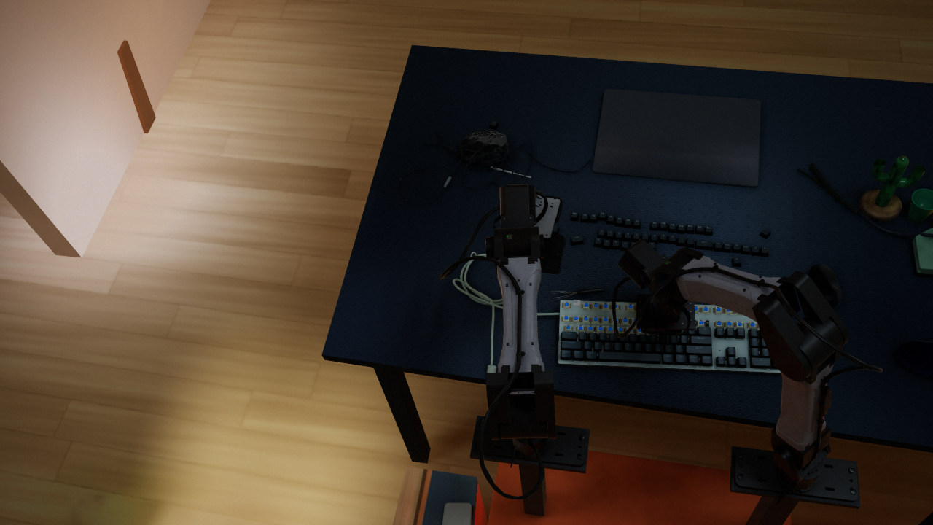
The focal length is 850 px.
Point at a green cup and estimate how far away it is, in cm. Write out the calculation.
Location: (920, 208)
Endpoints: (918, 223), (925, 188)
Span in the image = sqrt((925 - 918)**2 + (223 - 188)**2) = 36 px
Real span ~ 7.2 cm
Distance = focal length * real span / span in the image = 850 * 7.2 / 36 = 170.0 cm
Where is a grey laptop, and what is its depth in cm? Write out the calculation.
Location: (630, 149)
Endpoints: (598, 129), (759, 144)
Span in the image = sqrt((759 - 598)**2 + (144 - 129)**2) = 162 px
Real span ~ 35.4 cm
Distance = focal length * real span / span in the image = 850 * 35.4 / 162 = 185.7 cm
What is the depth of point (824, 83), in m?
1.97
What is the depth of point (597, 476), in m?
1.87
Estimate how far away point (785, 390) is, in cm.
127.7
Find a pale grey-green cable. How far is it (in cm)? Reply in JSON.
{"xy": [490, 367], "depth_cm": 162.0}
